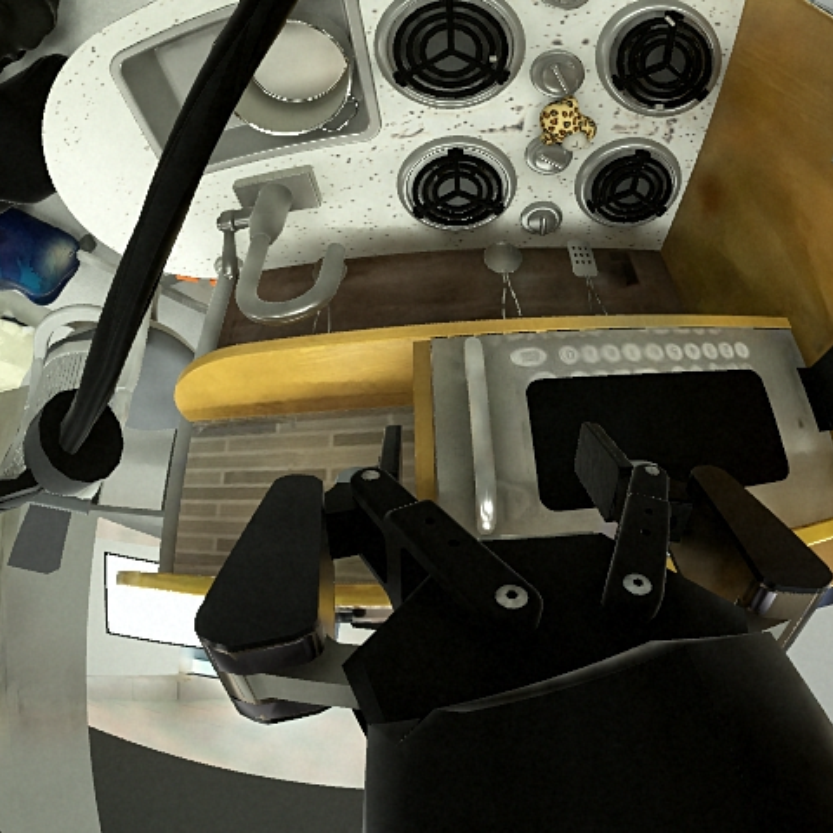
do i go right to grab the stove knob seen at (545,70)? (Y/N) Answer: Y
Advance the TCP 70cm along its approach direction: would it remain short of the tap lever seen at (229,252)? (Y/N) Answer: N
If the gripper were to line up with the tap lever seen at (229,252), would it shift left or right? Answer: Left
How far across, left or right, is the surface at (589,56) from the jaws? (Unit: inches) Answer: Right 5.1in
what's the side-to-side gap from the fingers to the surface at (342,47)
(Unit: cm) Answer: Left 9.5cm
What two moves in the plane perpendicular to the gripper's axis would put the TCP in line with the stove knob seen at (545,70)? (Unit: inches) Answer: Right 3.5in; up 9.6in
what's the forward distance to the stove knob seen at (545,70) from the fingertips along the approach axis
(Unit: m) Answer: ~0.242m
